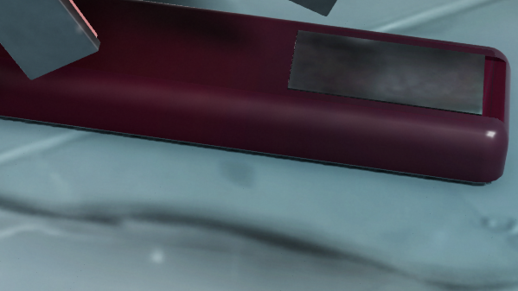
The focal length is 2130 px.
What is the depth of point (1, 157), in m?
0.598
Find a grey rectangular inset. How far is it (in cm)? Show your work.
Location: (446, 84)
Endpoints: (292, 59), (483, 85)
Span in the image = √((483 − 292)² + (85 − 59)²) = 193 px
Physical span ≈ 5.5 cm
Depth = focal length × physical span ÷ span in the image = 2130 × 5.5 ÷ 193 = 60.7 cm
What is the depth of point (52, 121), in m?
0.608
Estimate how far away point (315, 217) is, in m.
0.583
